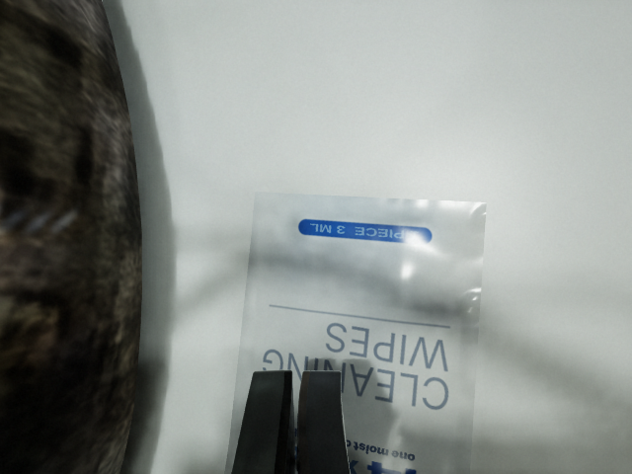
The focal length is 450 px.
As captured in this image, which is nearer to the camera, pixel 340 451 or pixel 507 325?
pixel 340 451

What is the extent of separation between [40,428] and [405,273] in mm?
80

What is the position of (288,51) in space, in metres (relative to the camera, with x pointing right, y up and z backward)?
(-0.007, 0.048, -0.117)

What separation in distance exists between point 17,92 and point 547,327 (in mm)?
115

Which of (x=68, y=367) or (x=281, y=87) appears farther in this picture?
(x=281, y=87)

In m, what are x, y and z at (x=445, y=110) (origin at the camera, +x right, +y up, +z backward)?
(0.030, 0.029, -0.105)

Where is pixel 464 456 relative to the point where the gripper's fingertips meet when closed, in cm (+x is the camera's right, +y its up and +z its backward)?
(3.6, -1.6, -1.4)

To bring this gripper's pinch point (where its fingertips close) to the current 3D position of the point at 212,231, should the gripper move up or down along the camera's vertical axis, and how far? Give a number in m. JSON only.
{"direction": "up", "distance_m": 0.034}

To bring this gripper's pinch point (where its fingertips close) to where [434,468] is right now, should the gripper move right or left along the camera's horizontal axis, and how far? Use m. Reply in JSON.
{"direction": "right", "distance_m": 0.029}

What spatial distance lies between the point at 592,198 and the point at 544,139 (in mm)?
16

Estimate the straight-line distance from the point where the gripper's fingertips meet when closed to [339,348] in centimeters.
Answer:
2.5

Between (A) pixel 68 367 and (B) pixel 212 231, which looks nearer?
(A) pixel 68 367

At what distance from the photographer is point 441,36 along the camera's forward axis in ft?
0.35

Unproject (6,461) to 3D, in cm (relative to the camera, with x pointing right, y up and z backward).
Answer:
(-5.5, -4.0, -8.1)

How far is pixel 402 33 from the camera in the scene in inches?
4.29

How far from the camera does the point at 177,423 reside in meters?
0.12

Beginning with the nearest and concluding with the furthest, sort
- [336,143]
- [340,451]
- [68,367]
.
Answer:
1. [340,451]
2. [68,367]
3. [336,143]

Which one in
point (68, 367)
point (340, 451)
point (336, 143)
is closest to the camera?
point (340, 451)

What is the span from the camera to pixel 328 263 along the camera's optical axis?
0.359ft

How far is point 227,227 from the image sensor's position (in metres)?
0.12

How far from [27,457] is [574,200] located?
0.12 m

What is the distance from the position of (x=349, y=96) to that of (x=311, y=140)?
1.4 centimetres

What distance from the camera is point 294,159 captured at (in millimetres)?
116

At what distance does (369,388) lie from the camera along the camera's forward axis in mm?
105

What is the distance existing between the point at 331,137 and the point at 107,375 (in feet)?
0.25

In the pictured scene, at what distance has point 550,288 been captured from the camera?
0.318 ft

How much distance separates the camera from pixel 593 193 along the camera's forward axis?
0.10 m
